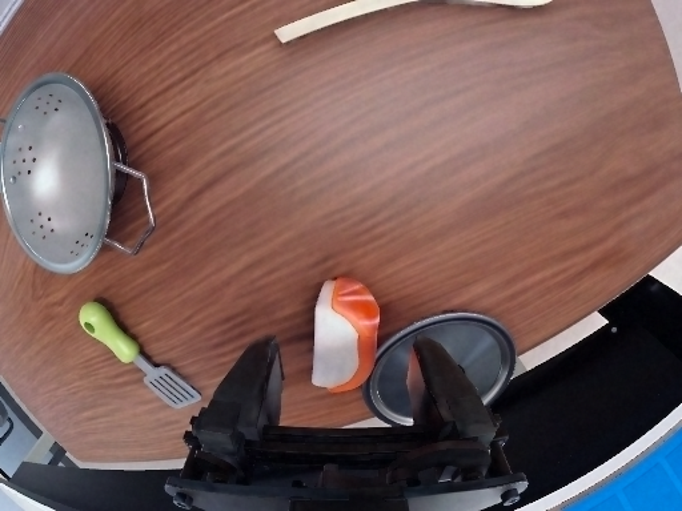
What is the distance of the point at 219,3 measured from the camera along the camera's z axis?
0.346 ft

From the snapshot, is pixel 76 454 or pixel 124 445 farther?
pixel 76 454

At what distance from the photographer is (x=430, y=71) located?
0.386 feet

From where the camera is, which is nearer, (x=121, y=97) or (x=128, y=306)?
(x=121, y=97)

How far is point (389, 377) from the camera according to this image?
0.574 ft

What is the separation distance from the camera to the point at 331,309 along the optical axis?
0.427 feet

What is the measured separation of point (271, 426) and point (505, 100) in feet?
0.530

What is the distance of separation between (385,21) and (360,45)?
1.7cm

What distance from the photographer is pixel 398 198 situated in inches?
5.47

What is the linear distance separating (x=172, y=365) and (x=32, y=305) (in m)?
0.147

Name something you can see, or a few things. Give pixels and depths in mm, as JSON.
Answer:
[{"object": "metal colander", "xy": [69, 189], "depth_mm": 127}, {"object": "slotted spatula", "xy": [107, 330], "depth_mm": 152}]

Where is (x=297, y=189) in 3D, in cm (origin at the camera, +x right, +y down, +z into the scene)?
(-1.9, -2.9, 13.8)

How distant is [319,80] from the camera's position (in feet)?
0.396

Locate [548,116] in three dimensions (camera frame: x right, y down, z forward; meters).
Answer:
(0.102, -0.068, 0.121)

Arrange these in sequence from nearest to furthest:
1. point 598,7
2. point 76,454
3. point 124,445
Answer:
1. point 598,7
2. point 124,445
3. point 76,454

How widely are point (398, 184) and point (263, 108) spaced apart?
69 millimetres

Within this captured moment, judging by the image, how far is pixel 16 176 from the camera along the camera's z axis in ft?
0.342

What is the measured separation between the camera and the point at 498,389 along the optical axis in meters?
0.176
